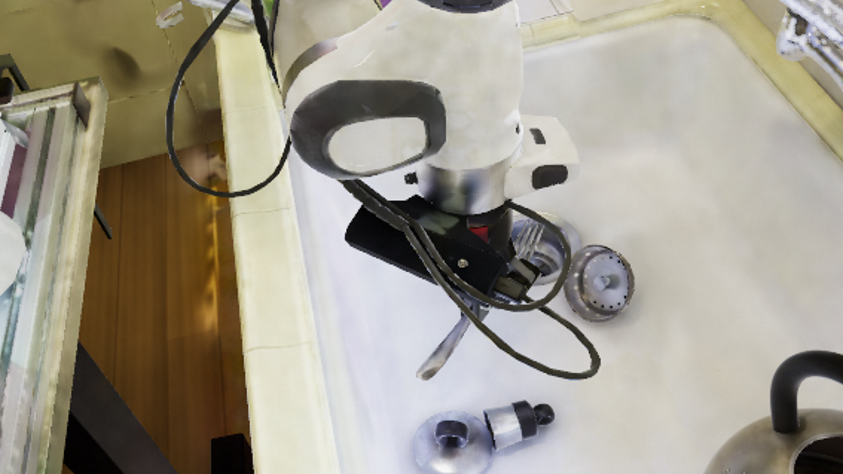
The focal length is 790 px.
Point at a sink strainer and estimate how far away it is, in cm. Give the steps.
Pixel: (592, 286)
Opposite edges: (599, 245), (599, 322)
Size in pixels = 322 - 245 = 77 px
Actual size ≈ 7.9 cm
Distance from the camera = focal length · actual size / size in pixels = 790 · 7.9 / 77 = 81.1 cm
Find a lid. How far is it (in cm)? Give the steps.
Pixel: (455, 442)
Opposite edges: (413, 446), (493, 446)
Size in pixels = 493 - 413 = 80 px
Actual size ≈ 7.5 cm
Distance from the camera = focal length · actual size / size in pixels = 790 · 7.5 / 80 = 74.1 cm
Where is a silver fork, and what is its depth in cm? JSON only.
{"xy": [451, 342], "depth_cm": 77.6}
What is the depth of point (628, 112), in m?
0.942
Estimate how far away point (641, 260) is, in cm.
86.6
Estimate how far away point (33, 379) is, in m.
0.616
